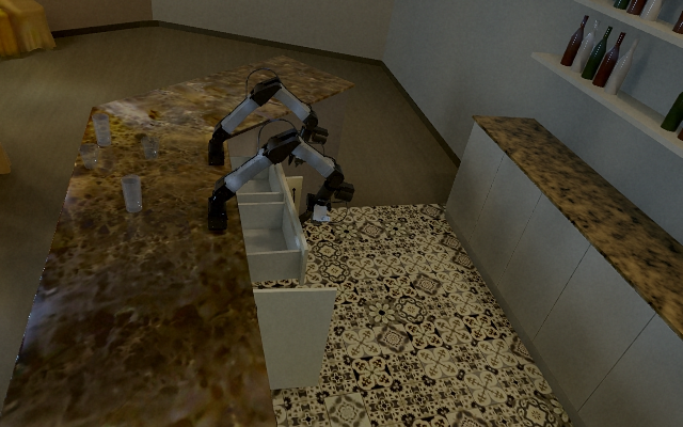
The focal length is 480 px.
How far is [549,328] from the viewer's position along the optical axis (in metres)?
2.67

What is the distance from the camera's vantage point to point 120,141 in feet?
7.24

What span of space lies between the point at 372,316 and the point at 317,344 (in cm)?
80.6

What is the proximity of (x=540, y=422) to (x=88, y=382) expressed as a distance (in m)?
2.22

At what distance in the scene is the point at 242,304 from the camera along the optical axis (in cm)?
153.0

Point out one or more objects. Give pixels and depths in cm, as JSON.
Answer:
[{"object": "tall frosted glass", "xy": [134, 180], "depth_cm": 179.2}, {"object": "clear glass", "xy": [86, 153], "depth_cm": 193.4}]

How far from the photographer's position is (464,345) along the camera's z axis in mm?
2837

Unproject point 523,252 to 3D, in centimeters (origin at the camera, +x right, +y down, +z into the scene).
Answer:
(110.3, 23.6, 288.0)

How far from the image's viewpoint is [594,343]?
7.692 feet

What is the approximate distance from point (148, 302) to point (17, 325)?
152.3cm

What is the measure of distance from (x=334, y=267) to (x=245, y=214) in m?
1.24

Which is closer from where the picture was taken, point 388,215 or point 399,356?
point 399,356

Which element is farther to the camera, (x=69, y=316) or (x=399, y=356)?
(x=399, y=356)

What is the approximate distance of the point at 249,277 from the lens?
163.3cm

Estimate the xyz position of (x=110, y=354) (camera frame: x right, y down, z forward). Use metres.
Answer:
(-0.639, 0.391, 1.314)

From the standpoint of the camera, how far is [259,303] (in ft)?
6.36

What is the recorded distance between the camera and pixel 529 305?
2826mm

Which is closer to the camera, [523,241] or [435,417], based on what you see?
[435,417]
